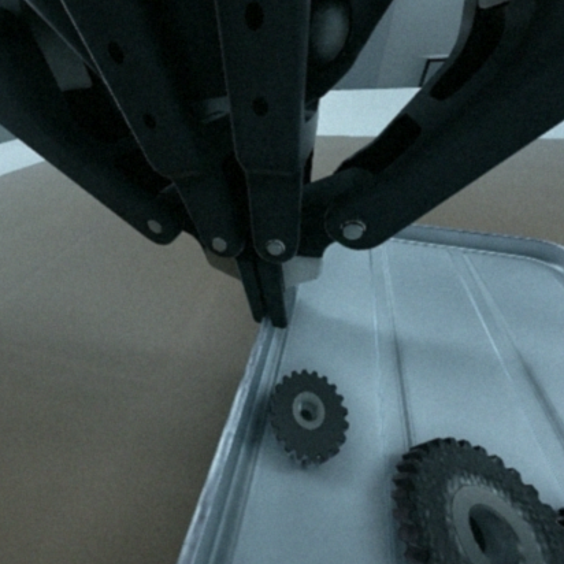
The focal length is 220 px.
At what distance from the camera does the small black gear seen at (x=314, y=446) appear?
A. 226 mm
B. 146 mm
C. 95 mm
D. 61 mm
D.

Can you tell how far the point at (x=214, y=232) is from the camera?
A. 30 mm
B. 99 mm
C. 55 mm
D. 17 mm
C.

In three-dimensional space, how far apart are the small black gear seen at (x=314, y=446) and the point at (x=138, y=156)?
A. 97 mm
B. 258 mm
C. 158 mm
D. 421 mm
A.

